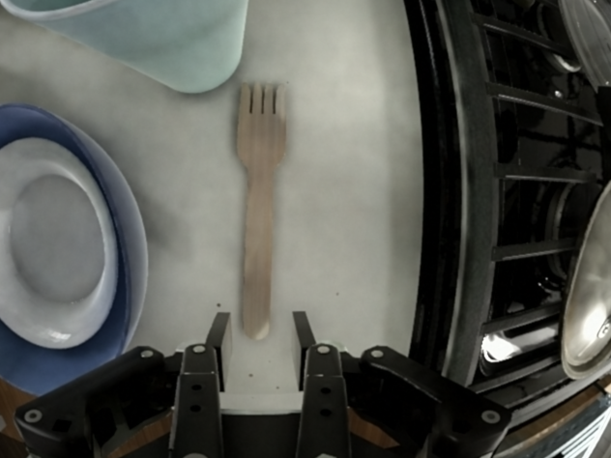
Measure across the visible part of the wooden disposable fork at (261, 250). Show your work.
Actual span ~ 14.0 cm
Edges: (261, 114), (261, 337)
Span in the image = 337 - 114 = 223 px
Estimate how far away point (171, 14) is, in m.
0.069
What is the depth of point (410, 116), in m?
0.176
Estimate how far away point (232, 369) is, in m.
0.198
